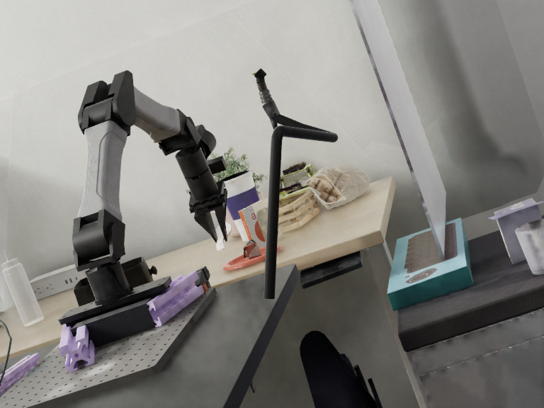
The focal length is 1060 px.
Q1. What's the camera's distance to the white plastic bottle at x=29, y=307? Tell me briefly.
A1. Around 2.55 metres.

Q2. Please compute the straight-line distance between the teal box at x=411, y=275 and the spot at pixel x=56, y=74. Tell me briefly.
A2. Approximately 1.33 metres.

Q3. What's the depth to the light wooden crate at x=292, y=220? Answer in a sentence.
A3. I'd say 2.52 metres.

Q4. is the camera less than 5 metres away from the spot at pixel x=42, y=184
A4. yes

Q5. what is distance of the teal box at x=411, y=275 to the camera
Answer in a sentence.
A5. I'd estimate 2.08 metres.

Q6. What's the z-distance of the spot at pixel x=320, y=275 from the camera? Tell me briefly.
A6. Depth: 2.13 metres.

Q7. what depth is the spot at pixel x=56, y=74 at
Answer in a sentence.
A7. It's roughly 2.95 metres from the lens.

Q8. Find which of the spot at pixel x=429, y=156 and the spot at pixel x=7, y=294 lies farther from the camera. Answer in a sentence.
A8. I think the spot at pixel x=7, y=294.

